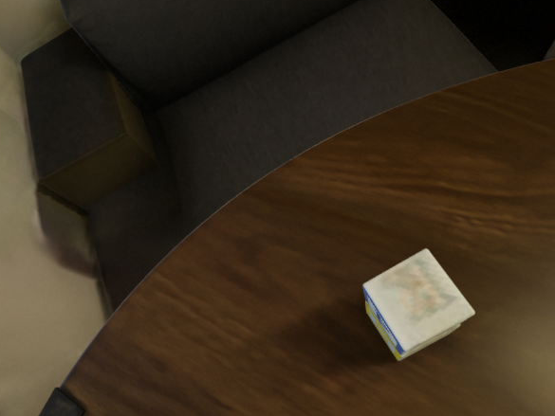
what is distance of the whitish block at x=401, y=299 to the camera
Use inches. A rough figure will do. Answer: 6
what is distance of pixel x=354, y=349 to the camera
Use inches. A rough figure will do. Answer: 8
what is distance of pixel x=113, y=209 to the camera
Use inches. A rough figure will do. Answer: 43
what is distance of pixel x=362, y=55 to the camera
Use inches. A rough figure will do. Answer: 44
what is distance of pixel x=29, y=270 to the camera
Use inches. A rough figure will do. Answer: 33
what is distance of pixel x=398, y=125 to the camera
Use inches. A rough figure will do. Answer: 10
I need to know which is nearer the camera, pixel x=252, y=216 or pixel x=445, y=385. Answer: pixel x=445, y=385
